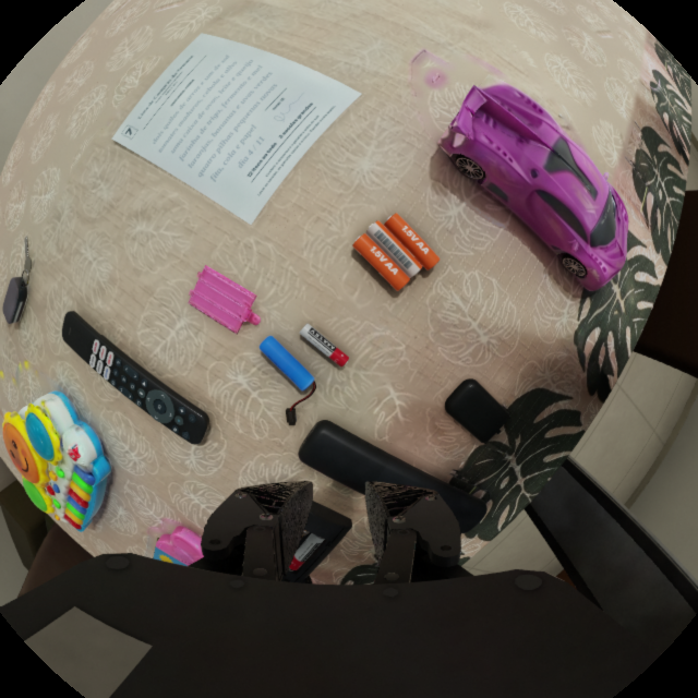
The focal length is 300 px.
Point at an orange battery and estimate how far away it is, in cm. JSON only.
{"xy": [389, 239], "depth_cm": 21.0}
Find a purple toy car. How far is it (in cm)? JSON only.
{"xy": [492, 154], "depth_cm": 16.6}
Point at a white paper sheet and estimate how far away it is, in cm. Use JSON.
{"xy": [199, 121], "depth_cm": 19.8}
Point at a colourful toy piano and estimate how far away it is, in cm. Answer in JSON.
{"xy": [34, 437], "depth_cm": 20.2}
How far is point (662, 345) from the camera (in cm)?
37.2
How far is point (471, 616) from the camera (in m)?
0.03
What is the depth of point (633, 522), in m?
0.26
